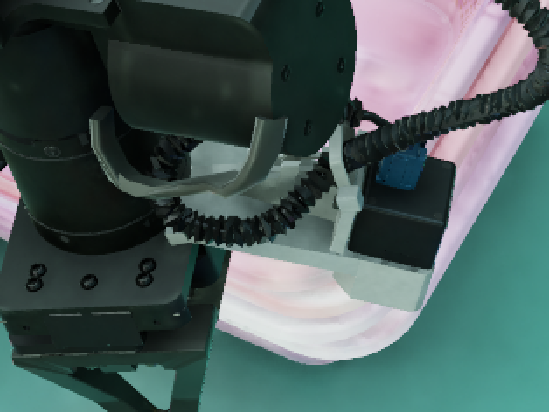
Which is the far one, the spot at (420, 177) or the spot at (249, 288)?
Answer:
The spot at (249, 288)
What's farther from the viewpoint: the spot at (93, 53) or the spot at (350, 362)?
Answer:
The spot at (350, 362)
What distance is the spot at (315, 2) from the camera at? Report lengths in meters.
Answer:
1.37m
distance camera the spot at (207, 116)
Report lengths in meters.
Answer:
1.37m
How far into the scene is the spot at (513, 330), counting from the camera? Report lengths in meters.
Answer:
1.80m
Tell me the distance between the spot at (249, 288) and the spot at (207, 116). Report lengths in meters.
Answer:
0.33m
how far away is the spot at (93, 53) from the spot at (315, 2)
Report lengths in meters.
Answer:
0.08m
